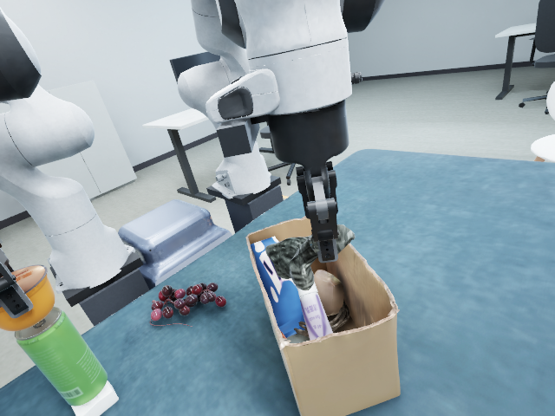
Seen from the camera, which is farther off, the red grapes located at (209, 296) or the green can located at (67, 354)?
The red grapes
Is the gap between the camera and the white capped tube located at (311, 303) smaller than 20 centimetres? (Y/N)
N
Guess how far the white box located at (101, 403) is from the lens. Report lengths in cm.
45 centimetres
How distant is the red grapes located at (209, 296) from the white box located at (101, 403)? Report lengths in cm.
21 centimetres
